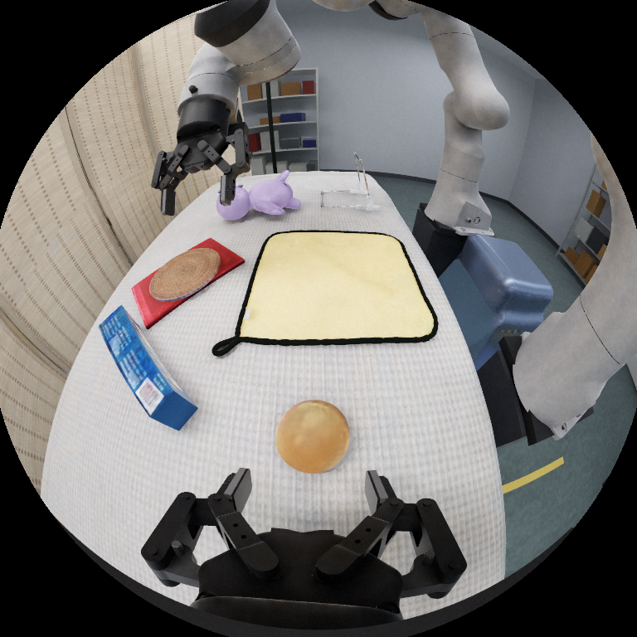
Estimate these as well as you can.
(1) If the end effector travels 40 cm straight along where it's pointed, does it stop short of the red booklet at (157, 309)?
Solution: no
(2) Sideways and up-down adjustment to point the claw at the brown woven round coaster at (189, 265) (centimeters)? Answer in a sentence.
Solution: Move the gripper 24.5 cm to the left and 24.3 cm up.
(3) How much should the hand move in the plane perpendicular to the gripper's axis to point right at the yellow towel at (347, 292) (centimeters)? Answer in a sentence.
Solution: The move is 5.3 cm to the right and 17.5 cm up.
(4) Q: how far are the fingertips from the blue carton box at (151, 372) (centimeters)? Tell me briefly.
Solution: Around 19.3 cm to the blue carton box at (151, 372).
(5) Is the spot at (309, 474) less than 4.2 cm away from the gripper tips or not?
Solution: no
(6) What is the up/down distance the TCP must travel in the tool frame to align with the red booklet at (157, 309) (centimeters)? Tell me briefly.
Solution: About 14.9 cm up.
